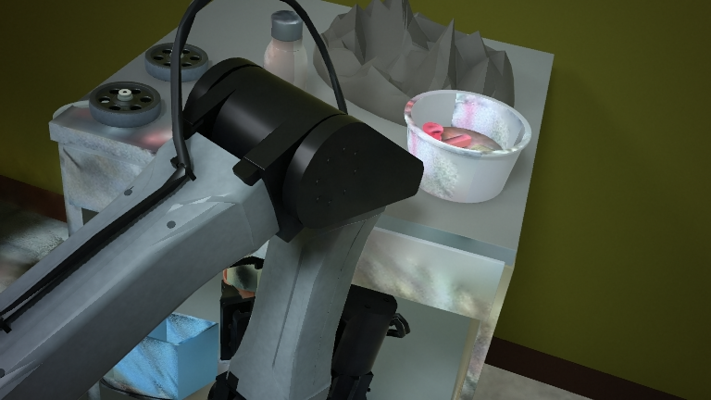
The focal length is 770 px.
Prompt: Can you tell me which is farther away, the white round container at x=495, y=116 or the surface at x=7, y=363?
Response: Looks like the white round container at x=495, y=116.

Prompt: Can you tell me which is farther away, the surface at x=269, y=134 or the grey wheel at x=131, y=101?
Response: Looks like the grey wheel at x=131, y=101.

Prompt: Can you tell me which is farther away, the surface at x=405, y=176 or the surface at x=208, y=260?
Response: Looks like the surface at x=405, y=176.

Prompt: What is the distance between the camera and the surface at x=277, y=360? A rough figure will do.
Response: Estimated at 52 cm.

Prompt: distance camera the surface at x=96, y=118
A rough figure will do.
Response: The surface at x=96, y=118 sits about 59 cm away.

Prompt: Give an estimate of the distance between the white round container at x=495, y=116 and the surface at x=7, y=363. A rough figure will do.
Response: Around 40 cm.

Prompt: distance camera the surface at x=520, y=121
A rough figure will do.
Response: I'd say 58 cm.

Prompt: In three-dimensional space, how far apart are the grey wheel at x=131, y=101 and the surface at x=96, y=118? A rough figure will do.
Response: Straight line: 3 cm.

